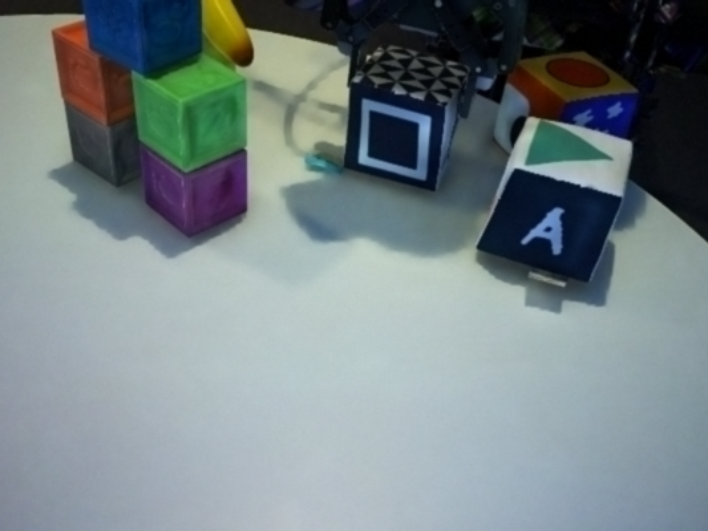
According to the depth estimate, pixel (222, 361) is 470 mm from the camera.
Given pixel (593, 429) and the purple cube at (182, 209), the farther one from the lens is the purple cube at (182, 209).
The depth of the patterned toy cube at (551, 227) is 531 mm.
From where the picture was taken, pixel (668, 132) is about 2301 mm away.
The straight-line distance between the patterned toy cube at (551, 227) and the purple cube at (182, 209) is 254 mm.
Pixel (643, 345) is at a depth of 517 mm.
